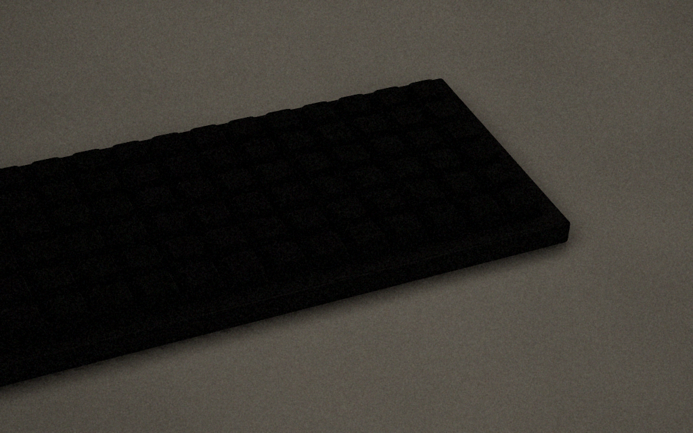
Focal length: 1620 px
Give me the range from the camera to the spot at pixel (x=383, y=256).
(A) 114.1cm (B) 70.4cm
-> (B)
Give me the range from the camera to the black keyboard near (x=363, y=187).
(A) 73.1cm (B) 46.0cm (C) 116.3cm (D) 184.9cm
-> (A)
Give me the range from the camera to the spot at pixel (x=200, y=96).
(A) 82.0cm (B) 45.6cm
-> (A)
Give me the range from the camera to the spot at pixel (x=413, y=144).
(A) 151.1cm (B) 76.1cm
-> (B)
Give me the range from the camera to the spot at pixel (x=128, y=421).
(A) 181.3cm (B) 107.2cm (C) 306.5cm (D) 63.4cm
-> (D)
